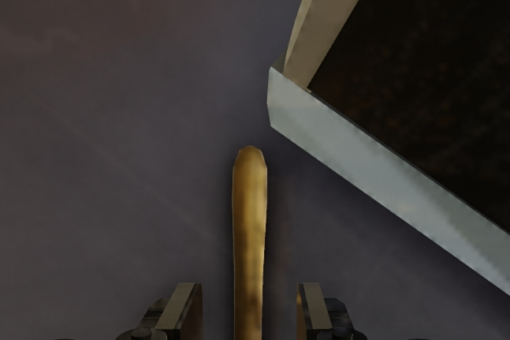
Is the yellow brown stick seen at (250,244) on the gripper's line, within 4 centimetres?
yep

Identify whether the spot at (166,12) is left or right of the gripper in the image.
left

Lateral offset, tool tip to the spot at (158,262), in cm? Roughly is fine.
left 3 centimetres

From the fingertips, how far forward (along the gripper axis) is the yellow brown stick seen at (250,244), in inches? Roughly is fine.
1 inch

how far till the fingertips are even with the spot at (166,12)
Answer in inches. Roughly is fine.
4 inches

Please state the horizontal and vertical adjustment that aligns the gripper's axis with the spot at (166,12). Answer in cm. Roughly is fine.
left 4 centimetres, then up 10 centimetres

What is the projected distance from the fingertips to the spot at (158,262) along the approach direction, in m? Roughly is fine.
0.03 metres

